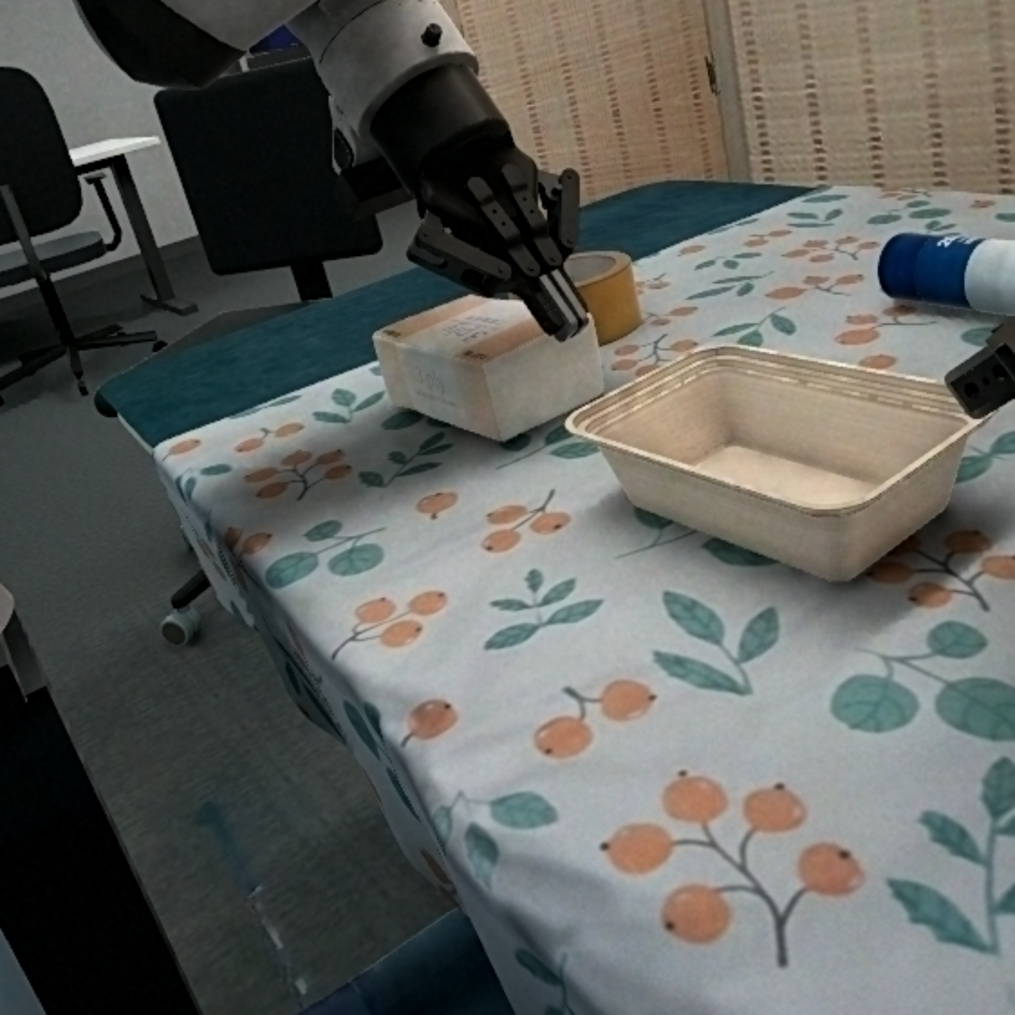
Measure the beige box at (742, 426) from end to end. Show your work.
Physical size ≈ 17.7 cm
Opposite edges: (628, 383), (946, 503)
Size in the image = √((946 - 628)² + (503 - 383)²) = 340 px
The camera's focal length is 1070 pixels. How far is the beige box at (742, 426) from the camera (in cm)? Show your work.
Depth = focal length × physical size / size in the image = 1070 × 17.7 / 340 = 55.7 cm
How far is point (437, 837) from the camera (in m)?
0.381
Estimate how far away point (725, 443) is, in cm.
59.5
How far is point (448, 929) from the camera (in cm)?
81.0
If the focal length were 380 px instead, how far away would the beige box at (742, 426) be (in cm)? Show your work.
Depth = focal length × physical size / size in the image = 380 × 17.7 / 340 = 19.8 cm
